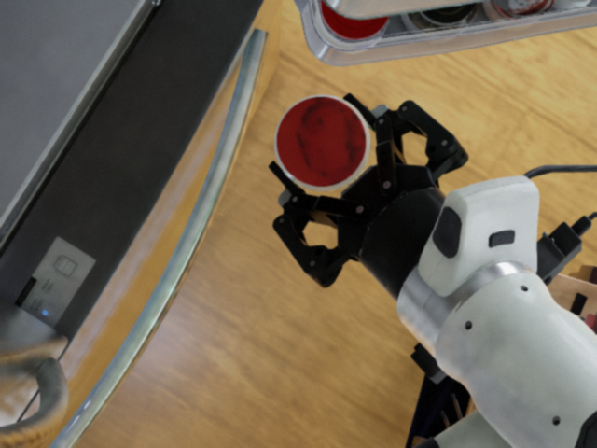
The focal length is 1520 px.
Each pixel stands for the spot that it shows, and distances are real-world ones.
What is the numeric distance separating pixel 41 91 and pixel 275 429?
1000mm

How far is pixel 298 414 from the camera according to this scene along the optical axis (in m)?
2.368

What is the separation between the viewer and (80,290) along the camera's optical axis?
153.4 cm

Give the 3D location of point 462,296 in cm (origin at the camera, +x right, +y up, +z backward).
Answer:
(10.3, -4.6, -95.9)

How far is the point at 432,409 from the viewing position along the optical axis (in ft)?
7.205

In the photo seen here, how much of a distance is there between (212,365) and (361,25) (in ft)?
3.585

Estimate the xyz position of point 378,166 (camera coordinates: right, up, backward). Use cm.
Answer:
(5.6, 4.0, -106.8)

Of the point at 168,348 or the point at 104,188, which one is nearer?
the point at 104,188

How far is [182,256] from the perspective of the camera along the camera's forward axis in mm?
1593

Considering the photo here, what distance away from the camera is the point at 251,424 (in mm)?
2367

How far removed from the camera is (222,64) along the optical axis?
1547 millimetres

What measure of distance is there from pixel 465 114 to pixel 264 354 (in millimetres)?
492

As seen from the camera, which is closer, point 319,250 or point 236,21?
point 319,250

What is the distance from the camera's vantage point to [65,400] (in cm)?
121.9

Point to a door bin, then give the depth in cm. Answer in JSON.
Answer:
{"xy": [399, 43], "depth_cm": 138.0}

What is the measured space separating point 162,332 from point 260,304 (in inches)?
6.26

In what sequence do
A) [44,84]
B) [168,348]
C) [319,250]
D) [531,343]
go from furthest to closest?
[168,348] → [44,84] → [319,250] → [531,343]

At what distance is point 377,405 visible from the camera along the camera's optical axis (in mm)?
2370
